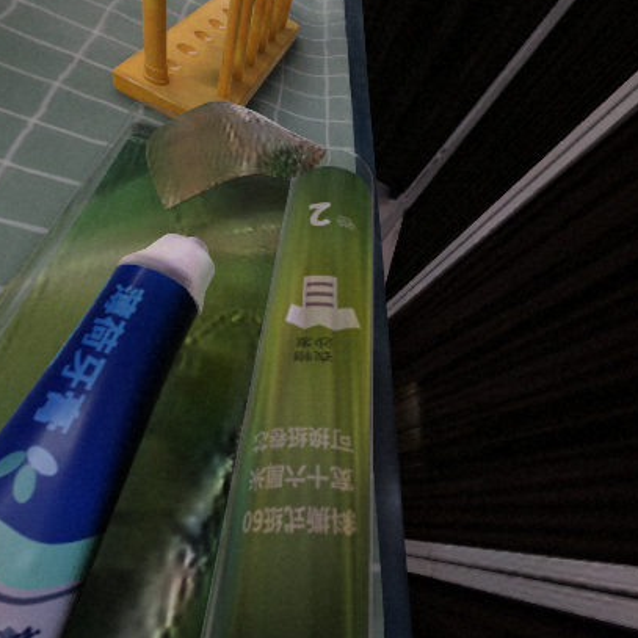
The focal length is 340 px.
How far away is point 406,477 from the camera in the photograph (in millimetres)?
613

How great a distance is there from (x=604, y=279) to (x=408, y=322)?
0.391m

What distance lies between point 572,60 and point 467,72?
12.06 inches

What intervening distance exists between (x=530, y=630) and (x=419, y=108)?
1046 millimetres

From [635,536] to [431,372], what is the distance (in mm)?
352

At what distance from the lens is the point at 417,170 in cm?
102.5

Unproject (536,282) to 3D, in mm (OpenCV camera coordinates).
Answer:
(302, -48, 453)

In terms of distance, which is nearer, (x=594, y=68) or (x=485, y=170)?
(x=594, y=68)

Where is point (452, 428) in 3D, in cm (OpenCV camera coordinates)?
(22.0, 18.2, 53.5)

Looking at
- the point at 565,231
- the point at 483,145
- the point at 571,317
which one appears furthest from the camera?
the point at 483,145

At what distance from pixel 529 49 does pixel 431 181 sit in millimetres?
353

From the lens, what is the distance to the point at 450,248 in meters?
0.645

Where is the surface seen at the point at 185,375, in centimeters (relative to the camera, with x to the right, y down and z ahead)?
(-6.4, 2.8, 16.6)

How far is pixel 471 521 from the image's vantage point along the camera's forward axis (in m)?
0.458

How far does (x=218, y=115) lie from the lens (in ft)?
0.696

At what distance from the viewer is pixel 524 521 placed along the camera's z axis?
0.388m

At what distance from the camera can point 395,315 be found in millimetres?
796

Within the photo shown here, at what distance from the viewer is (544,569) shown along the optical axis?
13.42 inches

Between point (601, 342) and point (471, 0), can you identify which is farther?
point (471, 0)

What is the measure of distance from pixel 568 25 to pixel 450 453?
0.828 m

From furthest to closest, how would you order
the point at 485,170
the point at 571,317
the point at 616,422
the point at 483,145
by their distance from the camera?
the point at 483,145
the point at 485,170
the point at 571,317
the point at 616,422

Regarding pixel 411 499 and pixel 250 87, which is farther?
pixel 411 499

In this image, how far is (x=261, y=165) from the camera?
0.204 metres
